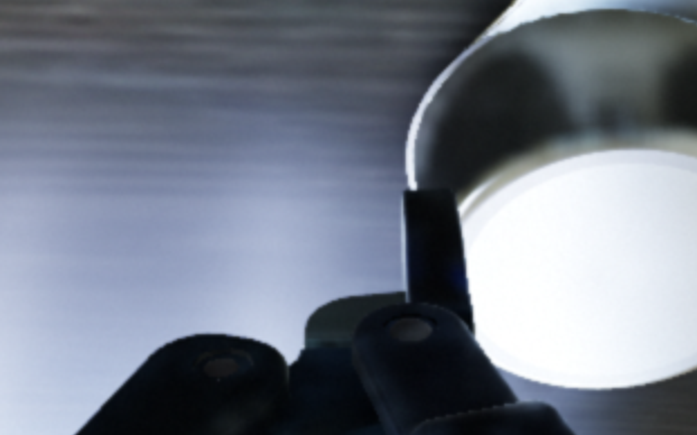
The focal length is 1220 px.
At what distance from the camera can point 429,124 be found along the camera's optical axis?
0.230 meters

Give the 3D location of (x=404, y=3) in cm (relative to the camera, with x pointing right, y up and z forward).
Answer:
(1.0, 3.9, 22.1)

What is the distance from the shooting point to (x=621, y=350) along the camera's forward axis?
230 mm

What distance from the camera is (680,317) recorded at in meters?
0.223

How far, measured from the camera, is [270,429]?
119 mm

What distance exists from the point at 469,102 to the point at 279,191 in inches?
2.05

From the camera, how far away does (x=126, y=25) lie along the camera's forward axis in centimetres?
22.7

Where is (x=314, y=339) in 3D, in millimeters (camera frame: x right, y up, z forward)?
(-4, -13, 134)

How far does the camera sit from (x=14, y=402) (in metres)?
0.299

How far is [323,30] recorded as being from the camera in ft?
0.741

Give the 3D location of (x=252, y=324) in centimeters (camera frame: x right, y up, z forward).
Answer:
(-2.2, -2.4, 27.8)

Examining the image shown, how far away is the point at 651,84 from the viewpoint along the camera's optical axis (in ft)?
0.667

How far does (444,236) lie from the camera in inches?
5.93
